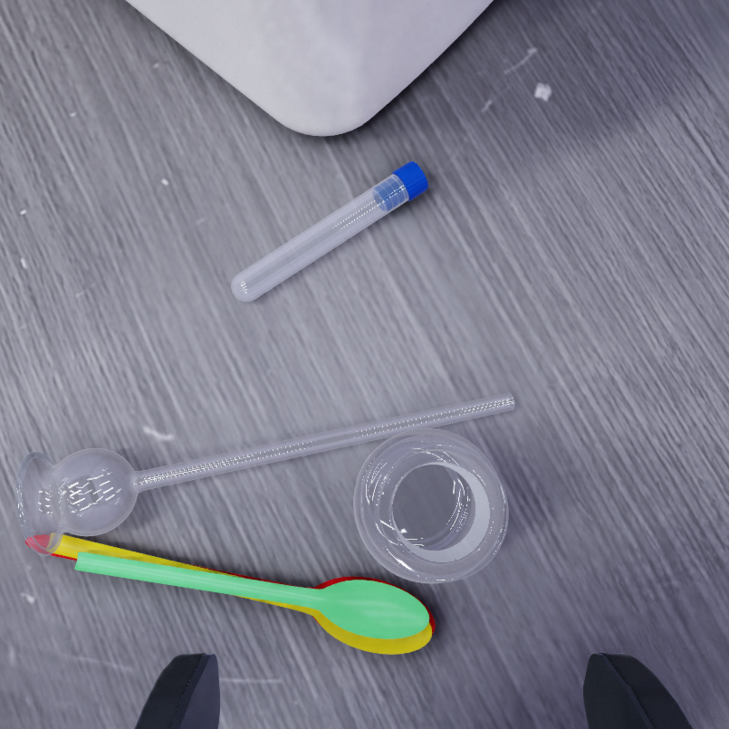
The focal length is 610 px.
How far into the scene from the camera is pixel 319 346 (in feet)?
0.78

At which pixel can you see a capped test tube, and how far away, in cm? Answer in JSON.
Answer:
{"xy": [360, 216], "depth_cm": 23.4}

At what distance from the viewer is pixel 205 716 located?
0.10m

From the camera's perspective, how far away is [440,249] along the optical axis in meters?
0.24

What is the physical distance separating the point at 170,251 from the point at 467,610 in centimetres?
17.8

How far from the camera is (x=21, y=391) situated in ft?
0.77

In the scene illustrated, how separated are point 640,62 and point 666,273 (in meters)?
0.09

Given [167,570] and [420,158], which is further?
[420,158]

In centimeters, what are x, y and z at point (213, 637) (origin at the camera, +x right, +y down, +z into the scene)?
(-5.4, 9.7, 22.1)

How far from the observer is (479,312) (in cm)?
24.1

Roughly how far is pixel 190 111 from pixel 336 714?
240mm

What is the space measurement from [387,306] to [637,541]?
12.8cm

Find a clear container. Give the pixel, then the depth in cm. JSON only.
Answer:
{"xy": [428, 490], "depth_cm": 22.3}

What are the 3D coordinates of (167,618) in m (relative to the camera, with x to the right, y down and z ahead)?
(-0.071, 0.091, 0.222)

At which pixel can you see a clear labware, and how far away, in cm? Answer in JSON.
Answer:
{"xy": [95, 506], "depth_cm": 19.9}

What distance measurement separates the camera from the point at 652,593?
8.87 inches

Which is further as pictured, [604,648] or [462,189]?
[462,189]

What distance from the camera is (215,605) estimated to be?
22.3cm

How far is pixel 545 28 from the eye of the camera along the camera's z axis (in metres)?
0.26
